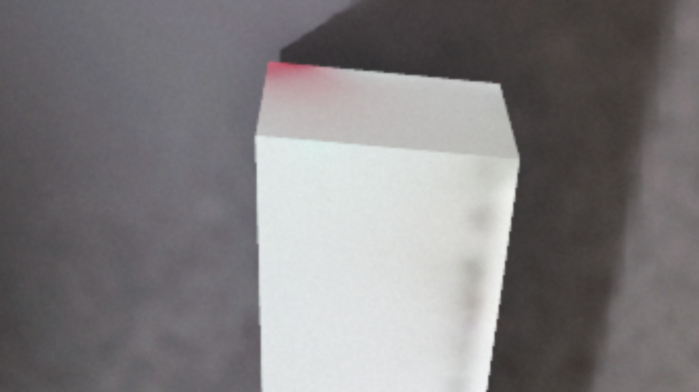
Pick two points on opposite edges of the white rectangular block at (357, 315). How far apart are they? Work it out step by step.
Physical span ≈ 2.9 cm
Opposite edges: (261, 311), (496, 323)
Span in pixels = √((496 − 261)² + (323 − 311)²) = 235 px
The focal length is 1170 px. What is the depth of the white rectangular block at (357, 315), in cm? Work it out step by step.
Depth = focal length × physical span / span in pixels = 1170 × 2.9 / 235 = 14.4 cm
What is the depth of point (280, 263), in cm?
14.2
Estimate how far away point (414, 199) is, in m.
0.138
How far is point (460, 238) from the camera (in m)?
0.141
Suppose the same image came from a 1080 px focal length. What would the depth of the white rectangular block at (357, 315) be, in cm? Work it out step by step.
Depth = focal length × physical span / span in pixels = 1080 × 2.9 / 235 = 13.3 cm
